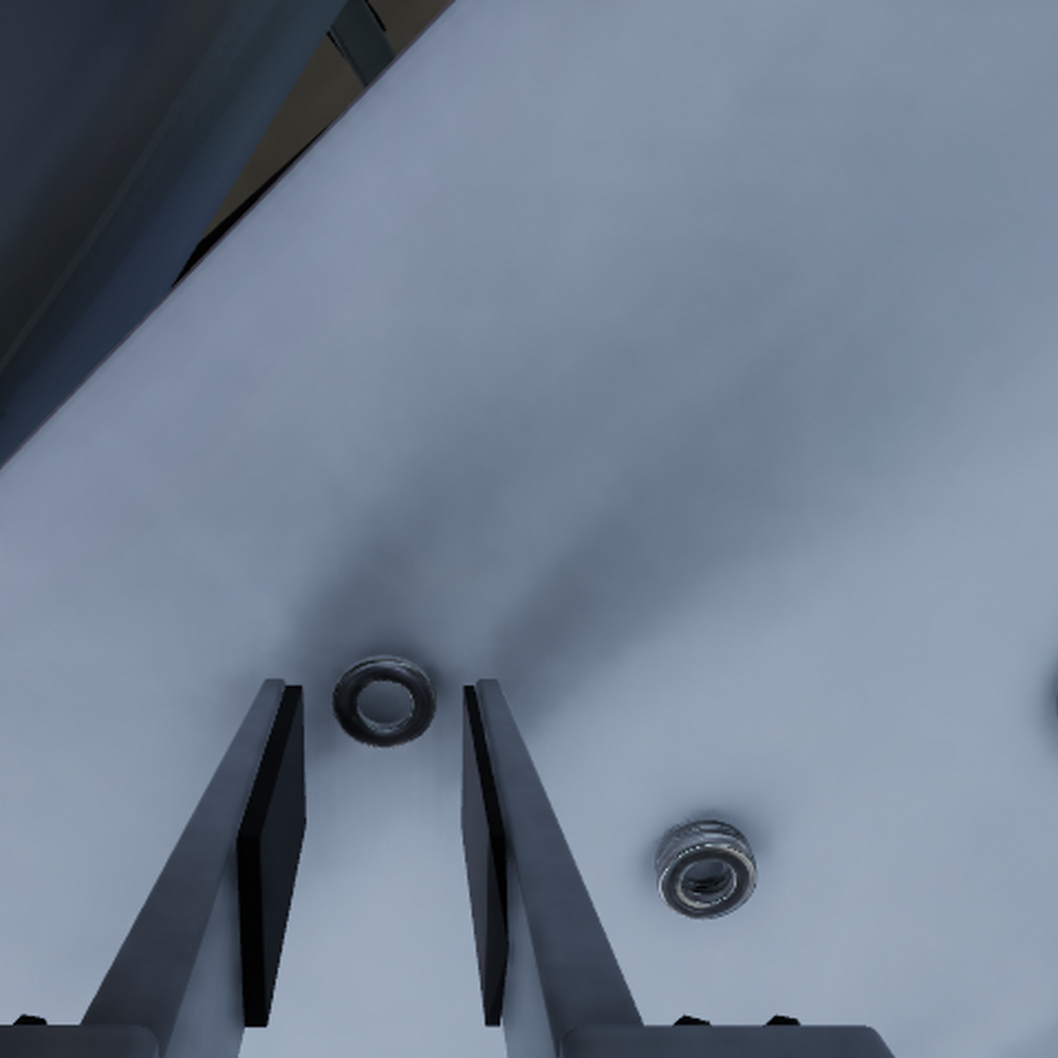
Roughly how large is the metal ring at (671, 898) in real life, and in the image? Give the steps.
True size ≈ 2.0 cm
Edge pixels: (656, 878), (756, 878)
Size in pixels = 756 − 656 = 100 px
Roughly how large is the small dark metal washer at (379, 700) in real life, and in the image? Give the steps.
True size ≈ 1.9 cm
Edge pixels: (333, 700), (435, 700)
Size in pixels = 435 − 333 = 102 px
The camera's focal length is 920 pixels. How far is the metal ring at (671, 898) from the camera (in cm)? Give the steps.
Distance = focal length × true size / size in pixels = 920 × 2.0 / 100 = 18.4 cm
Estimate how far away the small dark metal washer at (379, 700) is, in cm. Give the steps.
Distance = focal length × true size / size in pixels = 920 × 1.9 / 102 = 17.1 cm
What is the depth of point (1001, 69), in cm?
13.5
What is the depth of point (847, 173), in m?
0.14
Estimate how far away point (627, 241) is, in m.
0.14
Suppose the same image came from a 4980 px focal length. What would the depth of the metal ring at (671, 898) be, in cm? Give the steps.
Distance = focal length × true size / size in pixels = 4980 × 2.0 / 100 = 99.6 cm
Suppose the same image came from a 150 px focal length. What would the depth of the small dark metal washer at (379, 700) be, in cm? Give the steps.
Distance = focal length × true size / size in pixels = 150 × 1.9 / 102 = 2.8 cm
